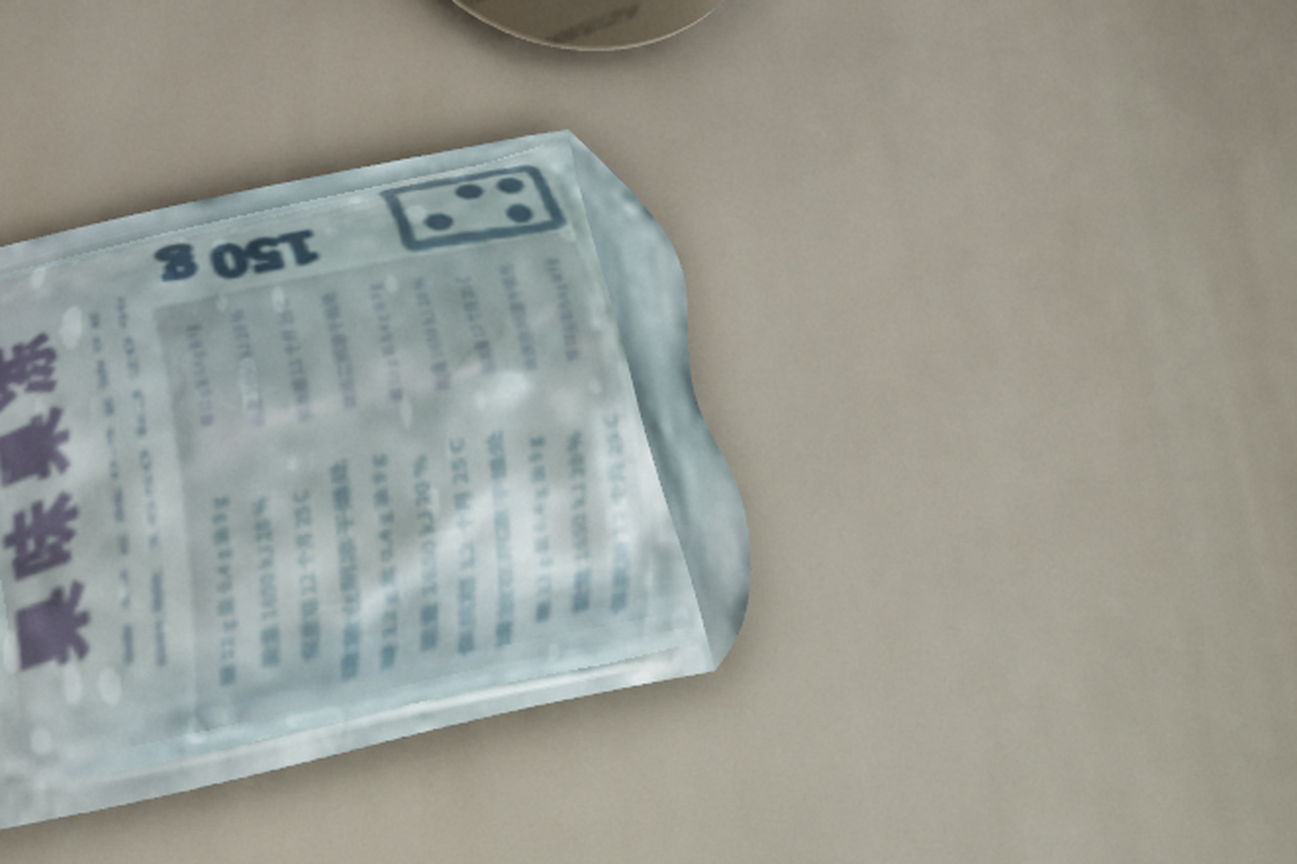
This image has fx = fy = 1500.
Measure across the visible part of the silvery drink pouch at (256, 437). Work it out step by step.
Physical size ≈ 8.2 cm
Edges: (202, 199), (329, 755)
Size in pixels = √((329 - 202)² + (755 - 199)²) = 570 px
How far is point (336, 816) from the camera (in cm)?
20.4
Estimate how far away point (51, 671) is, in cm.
19.2
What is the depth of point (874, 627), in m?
0.224
